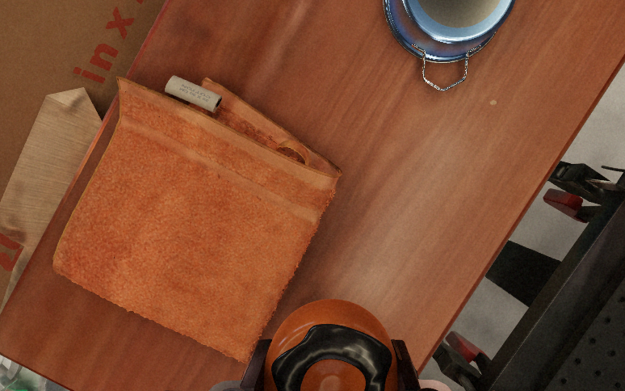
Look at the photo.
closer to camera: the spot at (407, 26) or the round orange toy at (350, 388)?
the round orange toy at (350, 388)
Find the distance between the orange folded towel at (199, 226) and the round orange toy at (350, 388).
0.166 m
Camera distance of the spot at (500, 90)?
0.265 m
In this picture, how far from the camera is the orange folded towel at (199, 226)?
0.261 m
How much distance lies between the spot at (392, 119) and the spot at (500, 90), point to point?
0.092 m
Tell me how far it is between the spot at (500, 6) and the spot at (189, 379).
0.395 m
